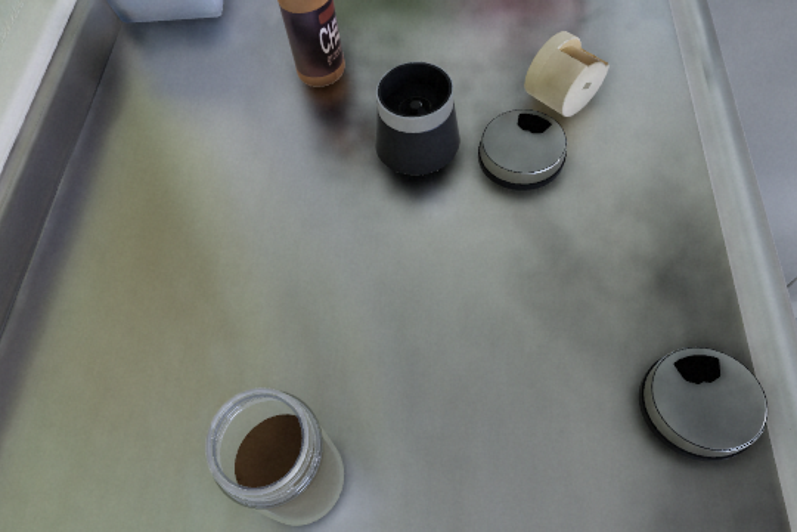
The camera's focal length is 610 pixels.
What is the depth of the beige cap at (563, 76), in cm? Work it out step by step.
Physical size ≈ 4.2 cm
Edge pixels: (546, 104), (581, 49)
Size in pixels = sqrt((581 - 546)^2 + (104 - 49)^2) = 65 px
Distance = focal length * physical size / size in pixels = 610 * 4.2 / 65 = 39.4 cm
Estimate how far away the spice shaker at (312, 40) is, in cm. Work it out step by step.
Physical size ≈ 3.7 cm
Edge pixels: (291, 46), (339, 33)
Size in pixels = sqrt((339 - 291)^2 + (46 - 33)^2) = 50 px
Distance = focal length * physical size / size in pixels = 610 * 3.7 / 50 = 45.1 cm
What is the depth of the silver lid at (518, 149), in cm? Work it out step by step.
Physical size ≈ 5.7 cm
Edge pixels: (478, 149), (566, 149)
Size in pixels = 566 - 478 = 88 px
Distance = focal length * physical size / size in pixels = 610 * 5.7 / 88 = 39.5 cm
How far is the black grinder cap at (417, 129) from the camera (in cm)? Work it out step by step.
Physical size ≈ 7.5 cm
Edge pixels: (417, 62), (417, 175)
Size in pixels = 175 - 62 = 113 px
Distance = focal length * physical size / size in pixels = 610 * 7.5 / 113 = 40.5 cm
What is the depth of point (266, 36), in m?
0.52
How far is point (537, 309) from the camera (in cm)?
36.8
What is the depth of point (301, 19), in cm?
42.3
